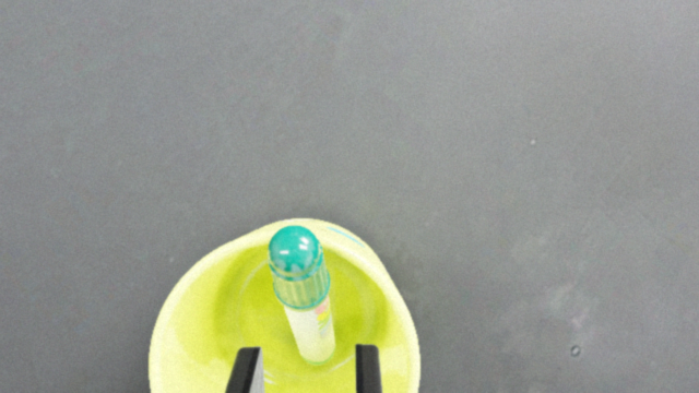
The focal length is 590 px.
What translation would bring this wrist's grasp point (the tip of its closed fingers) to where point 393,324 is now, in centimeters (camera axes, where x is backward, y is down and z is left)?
(-7.1, 0.2, -2.9)

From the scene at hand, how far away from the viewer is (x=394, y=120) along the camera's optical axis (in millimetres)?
280

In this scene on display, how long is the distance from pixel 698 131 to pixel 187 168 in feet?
0.806

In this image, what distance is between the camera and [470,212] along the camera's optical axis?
0.920 feet

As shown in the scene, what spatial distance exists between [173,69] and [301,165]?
76 millimetres

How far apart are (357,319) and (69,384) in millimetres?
141

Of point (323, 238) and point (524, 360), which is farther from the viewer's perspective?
point (524, 360)

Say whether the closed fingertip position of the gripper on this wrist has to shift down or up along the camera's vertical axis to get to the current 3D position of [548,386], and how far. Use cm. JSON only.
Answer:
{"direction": "down", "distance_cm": 4.3}

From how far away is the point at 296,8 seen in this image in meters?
0.278

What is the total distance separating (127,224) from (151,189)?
2.0cm

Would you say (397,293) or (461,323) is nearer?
(397,293)

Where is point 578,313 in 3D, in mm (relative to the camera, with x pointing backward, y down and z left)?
(-282, 56, -110)

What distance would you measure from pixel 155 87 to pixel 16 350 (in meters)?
0.141

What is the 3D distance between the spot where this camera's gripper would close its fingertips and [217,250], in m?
0.049

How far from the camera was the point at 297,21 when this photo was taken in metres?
0.278

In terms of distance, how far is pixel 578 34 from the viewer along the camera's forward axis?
28.0 centimetres

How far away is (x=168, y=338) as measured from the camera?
0.626ft

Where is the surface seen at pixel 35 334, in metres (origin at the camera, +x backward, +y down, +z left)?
(-0.278, 0.066, 0.149)

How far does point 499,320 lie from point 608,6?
160mm

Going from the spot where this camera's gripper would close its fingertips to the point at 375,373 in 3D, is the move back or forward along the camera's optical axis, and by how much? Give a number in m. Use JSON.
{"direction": "back", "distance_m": 0.018}

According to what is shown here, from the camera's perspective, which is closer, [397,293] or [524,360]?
[397,293]

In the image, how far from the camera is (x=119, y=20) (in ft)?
0.909

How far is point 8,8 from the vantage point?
0.907 ft

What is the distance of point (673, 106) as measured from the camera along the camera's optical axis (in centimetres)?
28.2

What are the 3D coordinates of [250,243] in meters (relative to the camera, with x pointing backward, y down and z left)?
(-0.184, 0.015, 0.031)
